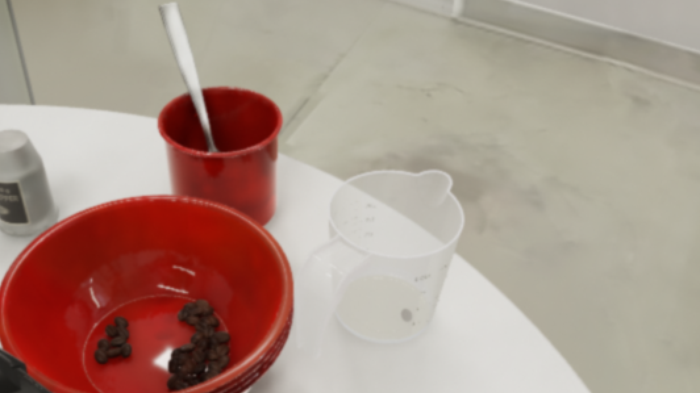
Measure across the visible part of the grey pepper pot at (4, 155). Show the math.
Physical size ≈ 7.8 cm
Opposite edges: (9, 130), (31, 236)
Size in pixels = √((31 − 9)² + (236 − 130)²) = 108 px
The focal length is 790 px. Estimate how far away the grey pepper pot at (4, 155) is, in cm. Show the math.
Distance = focal length × physical size / size in pixels = 790 × 7.8 / 108 = 57.1 cm
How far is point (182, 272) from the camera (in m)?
0.508
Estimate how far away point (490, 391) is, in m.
0.480
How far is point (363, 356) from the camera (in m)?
0.498
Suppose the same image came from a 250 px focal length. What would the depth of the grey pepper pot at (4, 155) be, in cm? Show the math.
Distance = focal length × physical size / size in pixels = 250 × 7.8 / 108 = 18.1 cm
